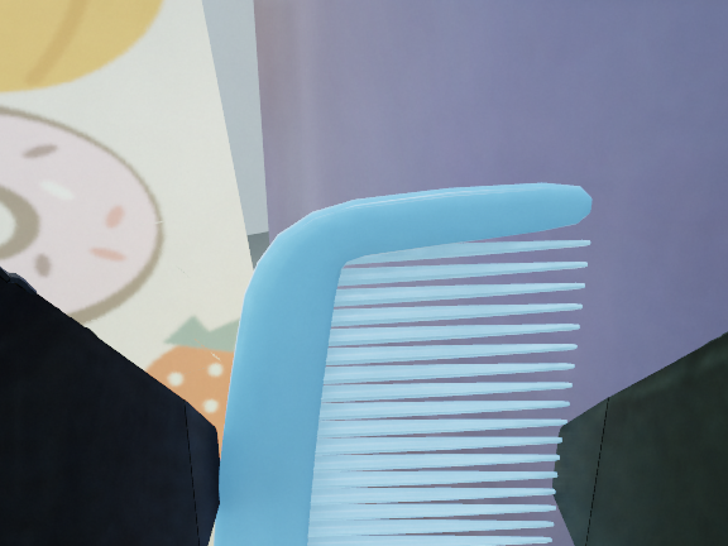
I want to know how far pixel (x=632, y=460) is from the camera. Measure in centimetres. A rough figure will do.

Approx. 7 cm.

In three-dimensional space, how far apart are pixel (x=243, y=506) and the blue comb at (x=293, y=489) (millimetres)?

Approx. 8 mm.

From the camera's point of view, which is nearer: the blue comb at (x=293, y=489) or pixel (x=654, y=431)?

Pixel (x=654, y=431).

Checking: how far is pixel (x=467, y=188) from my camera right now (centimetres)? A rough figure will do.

Approx. 8 cm.

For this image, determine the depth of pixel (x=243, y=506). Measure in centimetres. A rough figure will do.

Approx. 9 cm.

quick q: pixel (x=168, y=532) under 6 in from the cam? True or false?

True.

